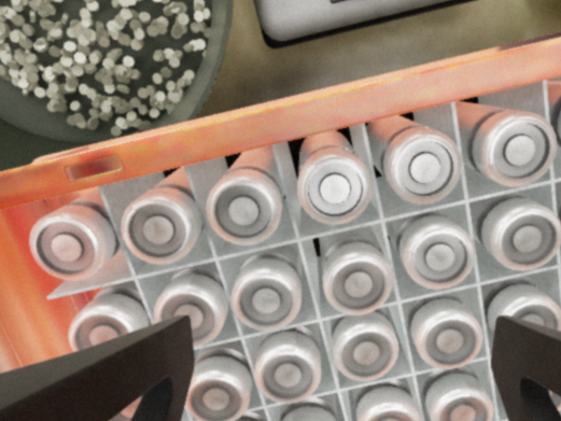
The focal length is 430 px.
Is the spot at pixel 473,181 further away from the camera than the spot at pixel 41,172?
yes
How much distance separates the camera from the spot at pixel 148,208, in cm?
19.7 centimeters
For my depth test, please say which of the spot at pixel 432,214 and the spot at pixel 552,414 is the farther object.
the spot at pixel 432,214
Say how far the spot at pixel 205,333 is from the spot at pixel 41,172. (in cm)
9.9 centimeters
